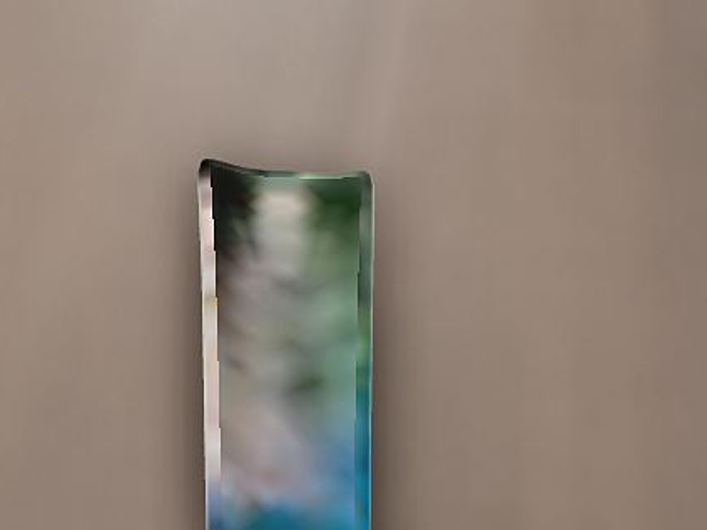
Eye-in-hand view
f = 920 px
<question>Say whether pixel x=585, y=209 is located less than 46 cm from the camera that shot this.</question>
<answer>Yes.</answer>
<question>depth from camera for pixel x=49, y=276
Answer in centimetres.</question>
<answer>20.5 cm.</answer>
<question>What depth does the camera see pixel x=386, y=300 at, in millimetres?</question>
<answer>209 mm.</answer>
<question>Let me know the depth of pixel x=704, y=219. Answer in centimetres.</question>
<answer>22.4 cm.</answer>
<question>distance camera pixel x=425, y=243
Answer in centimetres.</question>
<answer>21.6 cm.</answer>
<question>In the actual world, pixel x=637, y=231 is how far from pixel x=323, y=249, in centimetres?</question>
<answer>8.0 cm.</answer>
